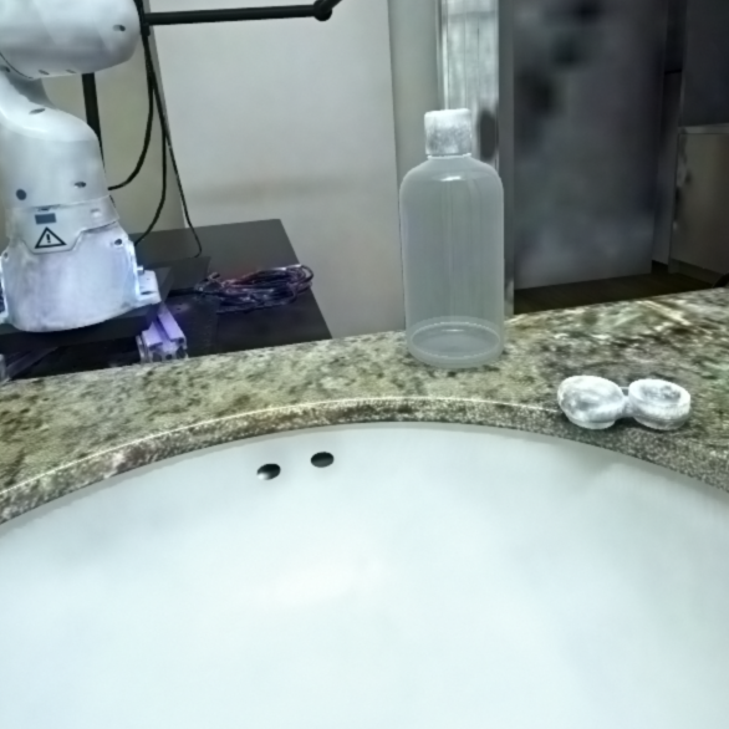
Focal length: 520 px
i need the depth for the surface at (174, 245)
132.5 centimeters

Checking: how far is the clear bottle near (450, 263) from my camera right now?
31.2 centimeters

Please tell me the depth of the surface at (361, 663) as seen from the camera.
31.5 centimeters

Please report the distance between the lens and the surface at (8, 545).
27.9 centimeters

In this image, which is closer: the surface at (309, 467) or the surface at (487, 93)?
The surface at (309, 467)

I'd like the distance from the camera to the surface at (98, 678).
29.3 centimeters

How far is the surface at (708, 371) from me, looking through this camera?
32.3 centimeters

